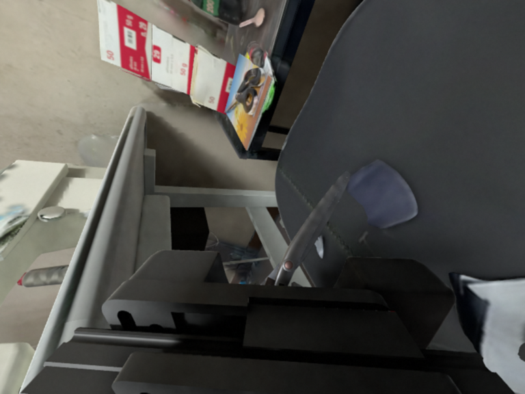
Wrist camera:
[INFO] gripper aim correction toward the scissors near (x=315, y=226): 3.8 cm to the right, then 3.7 cm up
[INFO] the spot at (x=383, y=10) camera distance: 21.2 cm
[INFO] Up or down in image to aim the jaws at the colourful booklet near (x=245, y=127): Up
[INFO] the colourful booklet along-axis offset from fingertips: 27.9 cm
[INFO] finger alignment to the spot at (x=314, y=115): 6.5 cm to the right, then 13.8 cm up
